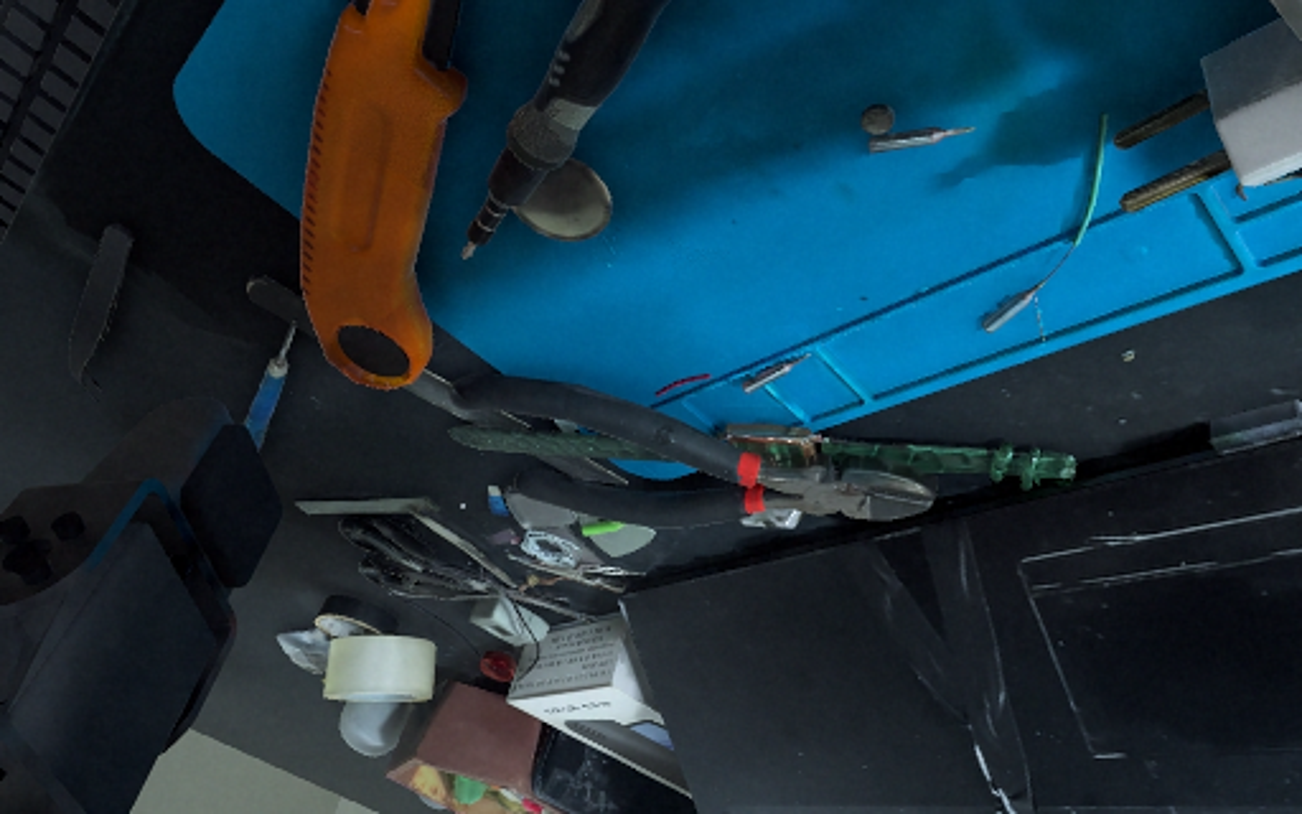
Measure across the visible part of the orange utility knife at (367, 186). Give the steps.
Physical size ≈ 3.2 cm
Edge pixels: (305, 178), (431, 196)
Size in the image = sqrt((431 - 305)^2 + (196 - 178)^2) = 127 px
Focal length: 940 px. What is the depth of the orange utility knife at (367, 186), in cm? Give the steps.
Depth = focal length * physical size / size in the image = 940 * 3.2 / 127 = 23.7 cm
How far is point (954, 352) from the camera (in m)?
0.26
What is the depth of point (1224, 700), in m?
0.26
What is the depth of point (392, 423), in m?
0.36
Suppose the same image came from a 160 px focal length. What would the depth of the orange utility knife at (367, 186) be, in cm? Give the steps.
Depth = focal length * physical size / size in the image = 160 * 3.2 / 127 = 4.0 cm
